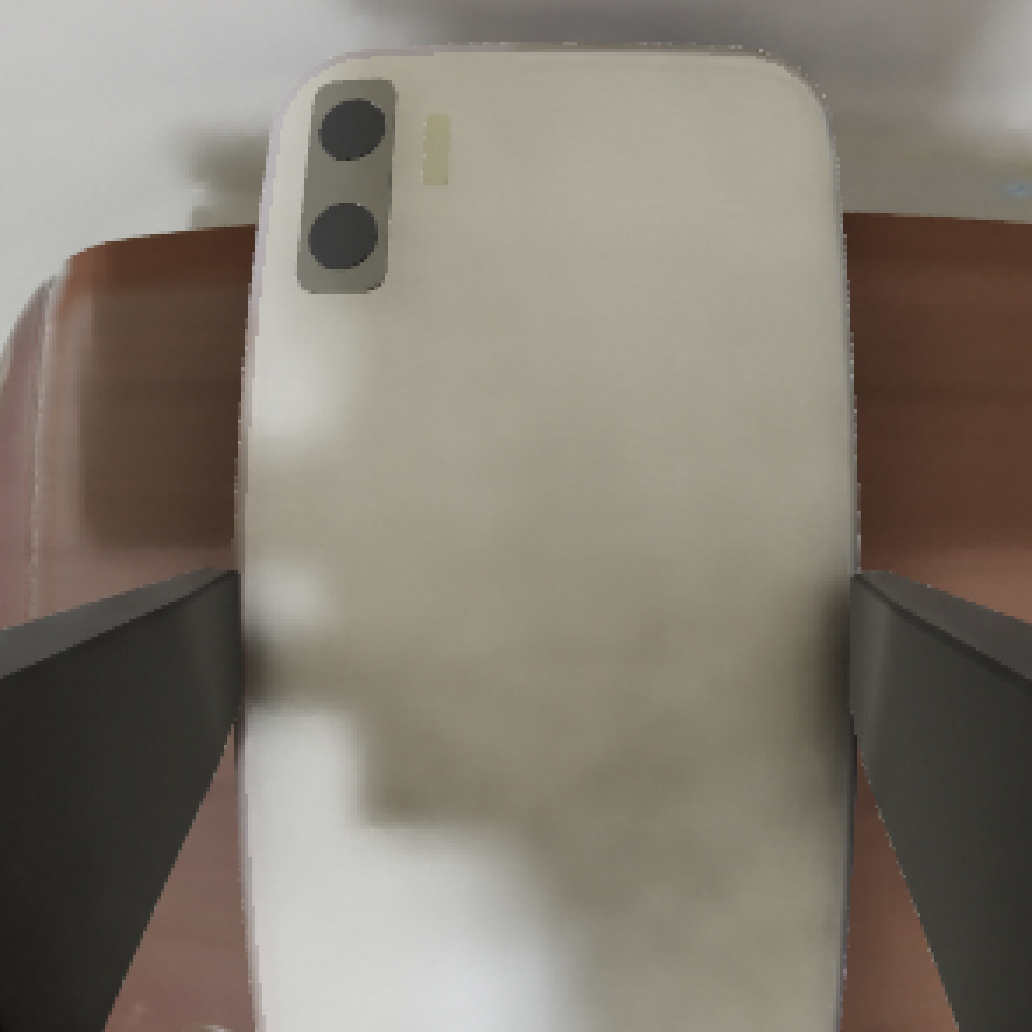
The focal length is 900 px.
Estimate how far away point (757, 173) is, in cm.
9.2
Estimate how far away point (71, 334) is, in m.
0.151
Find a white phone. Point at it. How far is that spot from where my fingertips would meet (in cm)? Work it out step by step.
Where the fingertips would meet: pixel (523, 627), depth: about 9.0 cm
White phone: pixel (495, 641), depth: about 8.6 cm
Ahead = object depth - fingertip depth = 8.6 - 9.0 = -0.4 cm
Right of the fingertips: about -0.2 cm
Down from the fingertips: about 0.1 cm
Straight-line distance = sqrt(ahead^2 + right^2 + down^2) = sqrt((-0.4)^2 + (-0.2)^2 + 0.1^2) = 0.5 cm
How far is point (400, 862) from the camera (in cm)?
8.3
